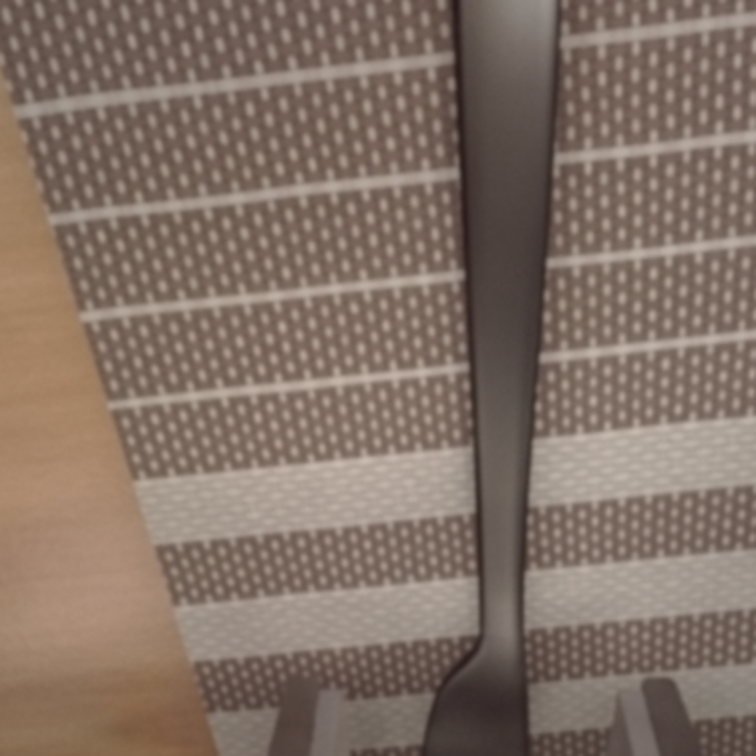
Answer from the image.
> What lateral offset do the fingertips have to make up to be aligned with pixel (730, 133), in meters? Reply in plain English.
Close to 0.029 m right.
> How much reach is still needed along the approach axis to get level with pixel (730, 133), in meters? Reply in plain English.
0.029 m.
